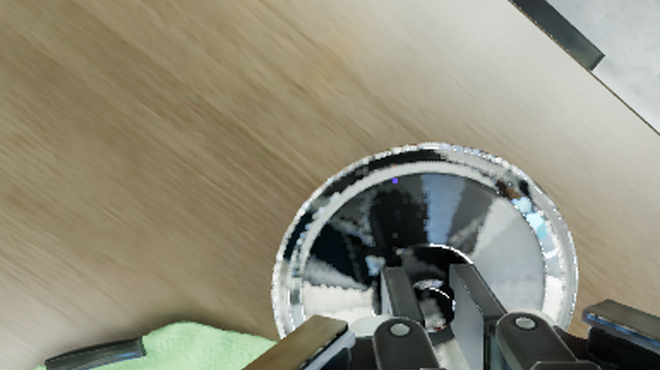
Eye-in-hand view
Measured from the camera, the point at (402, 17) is 0.21 m away.
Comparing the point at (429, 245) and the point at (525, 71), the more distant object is the point at (525, 71).
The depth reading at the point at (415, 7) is 0.21 m.
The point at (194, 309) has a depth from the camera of 0.24 m.
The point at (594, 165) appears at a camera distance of 0.23 m.
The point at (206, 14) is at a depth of 0.21 m.
